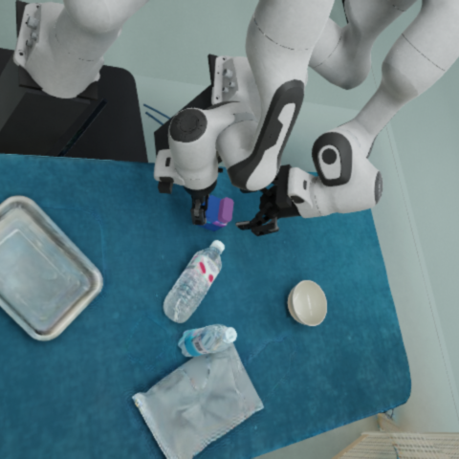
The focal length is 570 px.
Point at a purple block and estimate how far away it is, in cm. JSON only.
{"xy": [225, 211], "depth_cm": 133.5}
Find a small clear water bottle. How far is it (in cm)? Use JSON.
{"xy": [198, 343], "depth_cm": 118.2}
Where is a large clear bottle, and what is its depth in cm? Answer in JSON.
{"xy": [210, 262], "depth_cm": 128.7}
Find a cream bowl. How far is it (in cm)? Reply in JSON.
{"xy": [308, 297], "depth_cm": 150.9}
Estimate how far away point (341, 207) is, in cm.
118.8
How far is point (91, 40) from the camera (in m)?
1.072
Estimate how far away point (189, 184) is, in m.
1.144
